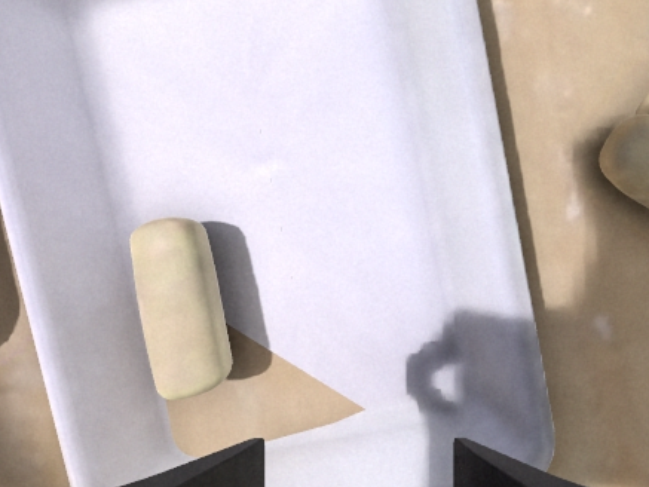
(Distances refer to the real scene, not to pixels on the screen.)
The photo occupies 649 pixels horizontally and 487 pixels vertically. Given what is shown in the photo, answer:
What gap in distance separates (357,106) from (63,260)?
0.124 metres

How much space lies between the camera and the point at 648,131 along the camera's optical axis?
11.0 cm

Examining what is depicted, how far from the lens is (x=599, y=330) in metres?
0.137

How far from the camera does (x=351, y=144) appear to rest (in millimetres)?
144

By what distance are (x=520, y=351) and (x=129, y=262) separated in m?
0.155

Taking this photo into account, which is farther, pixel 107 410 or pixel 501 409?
pixel 107 410

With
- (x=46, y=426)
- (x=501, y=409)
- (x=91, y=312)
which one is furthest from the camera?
(x=46, y=426)

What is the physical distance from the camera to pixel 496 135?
11.0 cm

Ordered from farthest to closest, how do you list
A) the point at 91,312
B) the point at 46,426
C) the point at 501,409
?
the point at 46,426
the point at 91,312
the point at 501,409

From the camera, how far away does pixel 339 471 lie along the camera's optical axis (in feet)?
0.462

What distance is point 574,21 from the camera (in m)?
0.132

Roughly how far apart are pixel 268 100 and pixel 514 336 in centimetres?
12.9

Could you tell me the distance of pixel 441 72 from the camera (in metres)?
0.121

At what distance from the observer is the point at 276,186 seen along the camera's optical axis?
150 millimetres

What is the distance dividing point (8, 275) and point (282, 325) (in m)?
0.118

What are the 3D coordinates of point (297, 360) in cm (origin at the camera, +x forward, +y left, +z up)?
(15.5, 0.9, -4.9)

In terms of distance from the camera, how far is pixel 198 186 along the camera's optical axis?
156 millimetres

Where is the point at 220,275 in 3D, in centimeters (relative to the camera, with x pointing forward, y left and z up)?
(15.7, 4.1, -1.3)

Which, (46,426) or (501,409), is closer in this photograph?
(501,409)

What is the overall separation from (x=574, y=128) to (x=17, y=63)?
21.3 centimetres

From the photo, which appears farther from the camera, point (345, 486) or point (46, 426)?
point (46, 426)

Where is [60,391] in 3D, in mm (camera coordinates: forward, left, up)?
(142, 91, -51)

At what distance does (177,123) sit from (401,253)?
0.348ft
